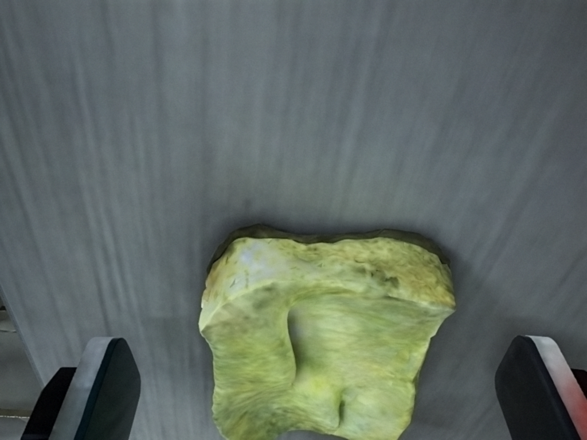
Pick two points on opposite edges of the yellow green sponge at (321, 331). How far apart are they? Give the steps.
Real size ≈ 4.6 cm
Edge pixels: (200, 331), (436, 331)
Size in the image = 436 - 200 = 236 px
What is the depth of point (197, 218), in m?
0.099
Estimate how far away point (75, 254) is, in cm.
10.6
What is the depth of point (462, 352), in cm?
12.9
